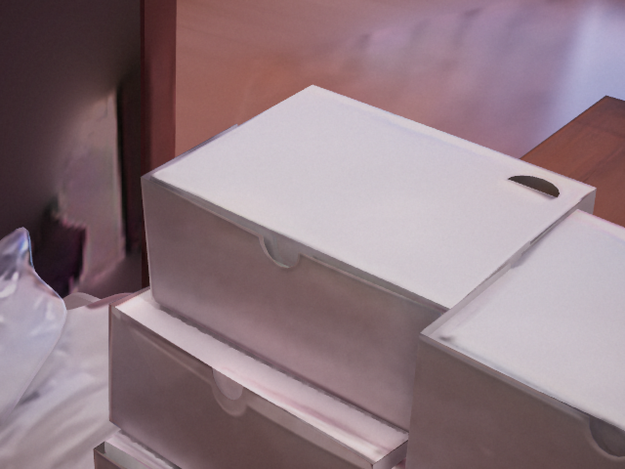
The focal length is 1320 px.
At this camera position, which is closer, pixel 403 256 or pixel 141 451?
pixel 403 256

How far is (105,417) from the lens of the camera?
1.095 meters

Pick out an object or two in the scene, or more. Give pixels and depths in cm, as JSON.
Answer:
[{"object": "white box", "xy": [292, 250], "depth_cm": 55.1}]

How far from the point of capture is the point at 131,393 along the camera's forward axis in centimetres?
63.2

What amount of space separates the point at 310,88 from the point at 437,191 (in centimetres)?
11.4

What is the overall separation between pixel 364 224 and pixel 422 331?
0.080 meters

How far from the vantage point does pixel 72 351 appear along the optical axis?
1.159 metres

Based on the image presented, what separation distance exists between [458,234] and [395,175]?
54 mm

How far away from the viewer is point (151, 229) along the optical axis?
597 mm

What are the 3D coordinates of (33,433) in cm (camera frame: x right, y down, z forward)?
(-22.5, 16.0, 106.4)

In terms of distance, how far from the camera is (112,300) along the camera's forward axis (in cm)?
124.2

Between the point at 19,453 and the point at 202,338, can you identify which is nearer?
the point at 202,338

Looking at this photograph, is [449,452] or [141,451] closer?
[449,452]

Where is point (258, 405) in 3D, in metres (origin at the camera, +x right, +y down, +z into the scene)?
(-0.023, 0.073, 0.566)

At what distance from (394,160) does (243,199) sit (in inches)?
2.99

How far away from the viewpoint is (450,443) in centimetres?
50.4

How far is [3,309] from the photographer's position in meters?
1.163

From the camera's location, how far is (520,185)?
585 mm
